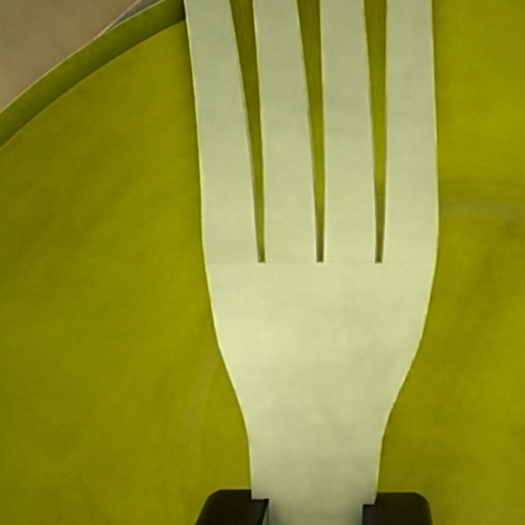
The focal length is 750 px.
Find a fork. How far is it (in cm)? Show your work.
Location: (289, 316)
Edge pixels: (202, 245), (437, 236)
Apparent span = sqrt((437 - 202)^2 + (245 - 236)^2) = 235 px
Actual span ≈ 2.5 cm
Depth = focal length * actual span / apparent span = 750 * 2.5 / 235 = 8.0 cm
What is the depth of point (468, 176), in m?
0.139
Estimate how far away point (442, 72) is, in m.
0.103
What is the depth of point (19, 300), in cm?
10.2
